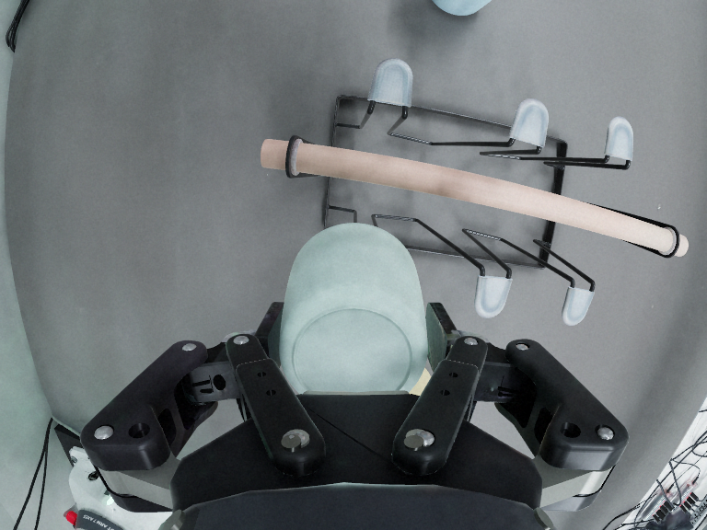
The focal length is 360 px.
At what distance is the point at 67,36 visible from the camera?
11.22 inches

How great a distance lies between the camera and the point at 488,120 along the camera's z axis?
0.291 meters

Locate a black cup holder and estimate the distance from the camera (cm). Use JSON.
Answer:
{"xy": [328, 162], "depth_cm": 15.0}

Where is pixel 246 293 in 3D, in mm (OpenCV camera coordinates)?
(-114, 31, 364)

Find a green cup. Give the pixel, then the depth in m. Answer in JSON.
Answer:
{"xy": [364, 322], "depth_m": 0.123}

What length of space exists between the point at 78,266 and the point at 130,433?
429 mm

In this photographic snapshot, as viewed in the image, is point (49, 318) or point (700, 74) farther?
point (49, 318)

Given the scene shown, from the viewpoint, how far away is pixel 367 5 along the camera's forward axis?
279 mm

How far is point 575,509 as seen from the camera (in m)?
0.068

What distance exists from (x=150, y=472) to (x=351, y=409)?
0.054m

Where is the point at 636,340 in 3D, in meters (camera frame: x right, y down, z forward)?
(0.375, 0.101, 0.360)

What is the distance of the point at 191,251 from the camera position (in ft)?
1.164

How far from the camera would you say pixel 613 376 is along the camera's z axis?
14.78 inches

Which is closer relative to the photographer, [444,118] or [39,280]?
[444,118]

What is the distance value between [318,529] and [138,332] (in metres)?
0.452

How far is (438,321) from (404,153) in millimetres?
221

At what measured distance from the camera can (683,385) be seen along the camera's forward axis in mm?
379

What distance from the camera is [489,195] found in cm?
15.1
